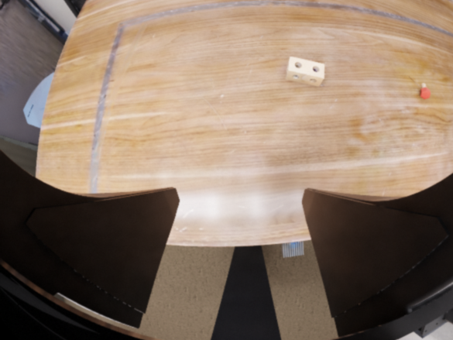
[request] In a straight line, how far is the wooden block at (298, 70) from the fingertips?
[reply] approx. 26.1 centimeters
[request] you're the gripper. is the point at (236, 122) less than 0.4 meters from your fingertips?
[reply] yes
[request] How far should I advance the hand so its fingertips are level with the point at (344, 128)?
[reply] approx. 20.4 centimeters
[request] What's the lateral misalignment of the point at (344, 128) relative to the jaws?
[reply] right by 16.6 centimeters
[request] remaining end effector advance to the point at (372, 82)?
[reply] approx. 27.2 centimeters
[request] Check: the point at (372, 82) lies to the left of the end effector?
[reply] no
